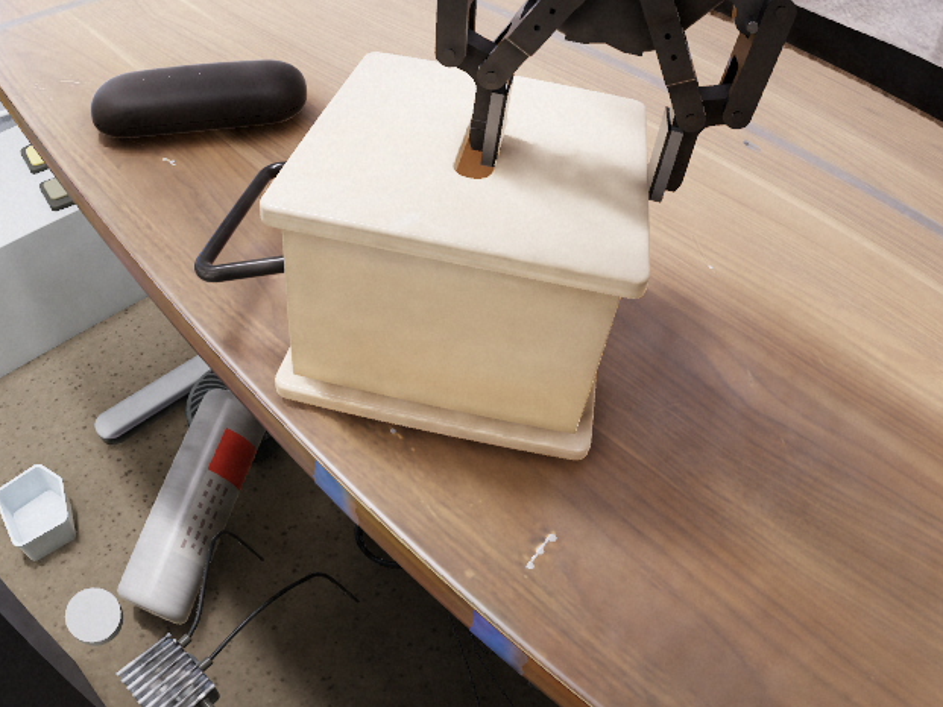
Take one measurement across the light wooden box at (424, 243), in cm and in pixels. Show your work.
True size ≈ 14.6 cm
Opposite edges: (261, 211), (646, 288)
Apparent size = √((646 - 261)² + (288 - 211)²) = 393 px
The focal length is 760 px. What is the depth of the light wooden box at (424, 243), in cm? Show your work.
Depth = focal length · true size / apparent size = 760 · 14.6 / 393 = 28.2 cm
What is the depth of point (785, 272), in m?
0.472
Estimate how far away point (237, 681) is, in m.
0.976
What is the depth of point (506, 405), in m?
0.333
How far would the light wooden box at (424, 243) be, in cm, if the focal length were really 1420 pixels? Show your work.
Depth = focal length · true size / apparent size = 1420 · 14.6 / 393 = 52.8 cm
